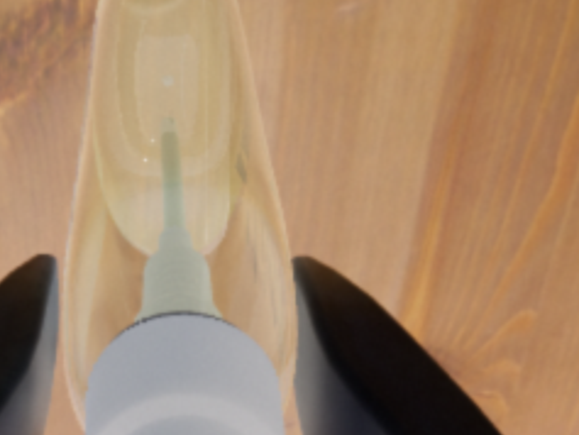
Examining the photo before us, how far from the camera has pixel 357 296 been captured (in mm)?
172

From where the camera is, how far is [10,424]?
5.96 inches

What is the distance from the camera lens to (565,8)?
322 millimetres

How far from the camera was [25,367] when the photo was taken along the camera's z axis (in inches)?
6.05

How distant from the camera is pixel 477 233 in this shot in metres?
0.37

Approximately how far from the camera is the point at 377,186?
35.7cm
